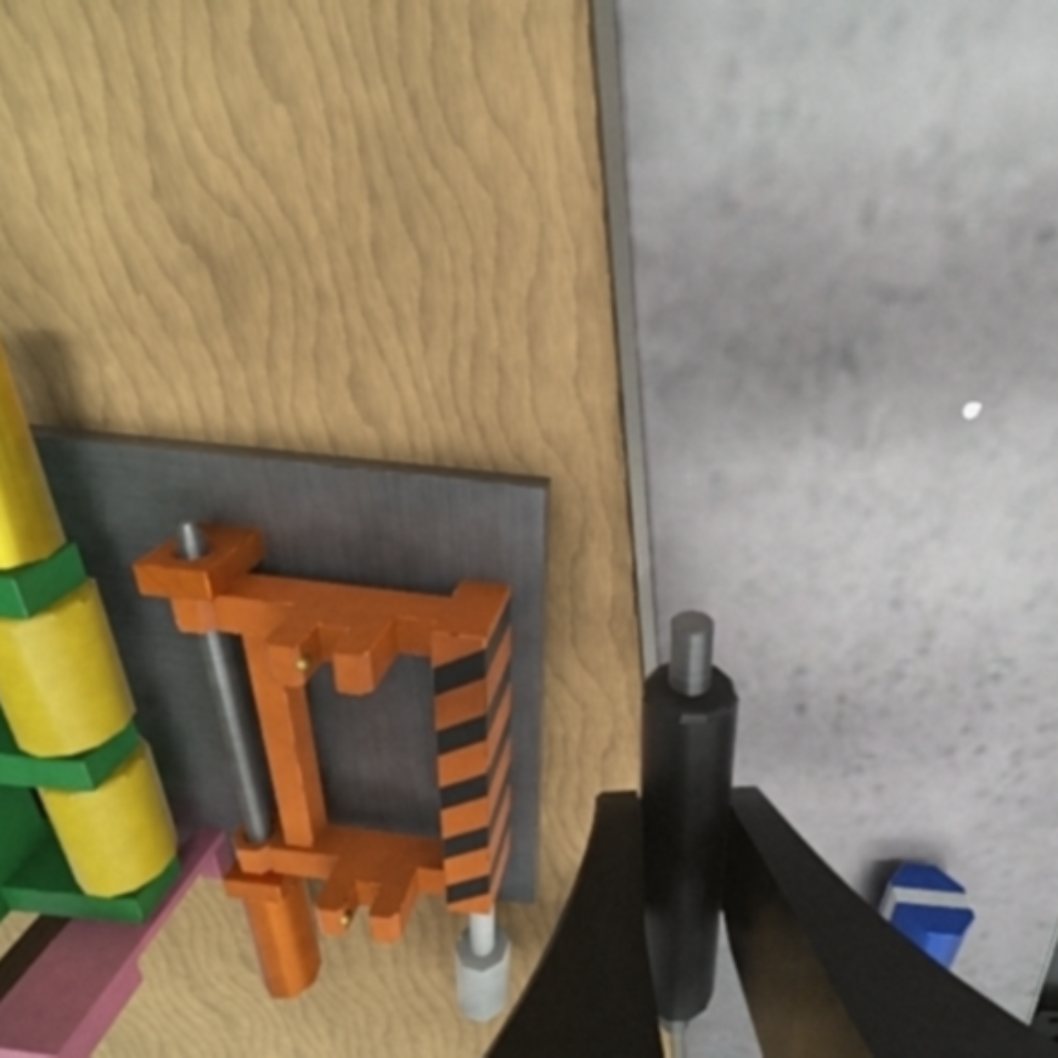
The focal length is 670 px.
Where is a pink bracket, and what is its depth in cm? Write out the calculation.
Location: (65, 972)
Edges: (70, 920), (141, 980)
Size in pixels = sqrt((141 - 70)**2 + (980 - 920)**2) = 93 px
Actual size ~ 2.5 cm
Distance from the camera = focal length * actual size / size in pixels = 670 * 2.5 / 93 = 18.0 cm
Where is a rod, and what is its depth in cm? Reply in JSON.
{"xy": [294, 941], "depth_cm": 20.2}
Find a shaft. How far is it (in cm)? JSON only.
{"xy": [4, 520], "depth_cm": 13.2}
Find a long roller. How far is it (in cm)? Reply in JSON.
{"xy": [687, 930], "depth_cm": 10.9}
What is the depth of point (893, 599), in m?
0.155
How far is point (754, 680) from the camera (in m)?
0.168
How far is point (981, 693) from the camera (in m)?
0.165
